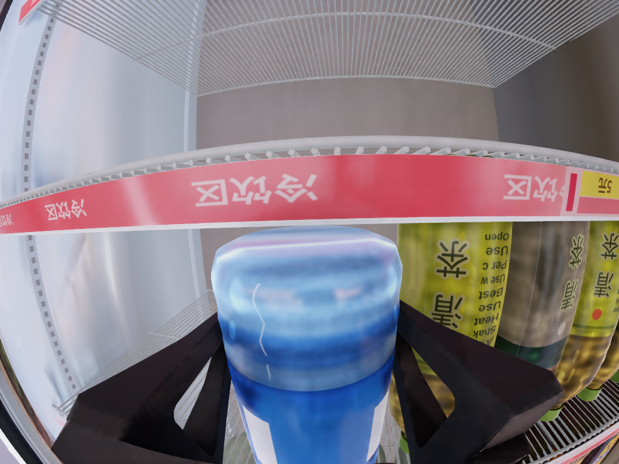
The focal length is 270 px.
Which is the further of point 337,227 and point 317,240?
point 337,227

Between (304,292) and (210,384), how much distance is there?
62 millimetres

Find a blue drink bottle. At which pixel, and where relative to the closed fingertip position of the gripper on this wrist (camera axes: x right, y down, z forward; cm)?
(322, 369), offset (0.4, 0.3, -4.3)

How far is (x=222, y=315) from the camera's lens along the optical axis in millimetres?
81

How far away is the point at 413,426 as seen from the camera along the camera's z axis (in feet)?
0.24

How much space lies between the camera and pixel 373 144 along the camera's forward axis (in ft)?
0.34

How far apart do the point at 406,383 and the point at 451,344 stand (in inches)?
1.40

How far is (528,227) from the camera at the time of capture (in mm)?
112

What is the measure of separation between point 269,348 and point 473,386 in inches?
2.08

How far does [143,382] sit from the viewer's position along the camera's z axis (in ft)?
0.17

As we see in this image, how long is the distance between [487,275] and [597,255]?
0.10m

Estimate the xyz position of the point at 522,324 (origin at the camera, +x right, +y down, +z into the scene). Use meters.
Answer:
(0.121, 0.052, 0.115)

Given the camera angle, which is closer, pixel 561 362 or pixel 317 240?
pixel 317 240

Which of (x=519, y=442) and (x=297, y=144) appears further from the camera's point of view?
(x=297, y=144)

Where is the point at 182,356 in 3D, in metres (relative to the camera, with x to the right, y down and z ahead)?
(-0.036, 0.035, 0.065)

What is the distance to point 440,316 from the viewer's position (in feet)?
0.38

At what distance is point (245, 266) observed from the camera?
7.2 cm

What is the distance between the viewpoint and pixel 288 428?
0.07 meters
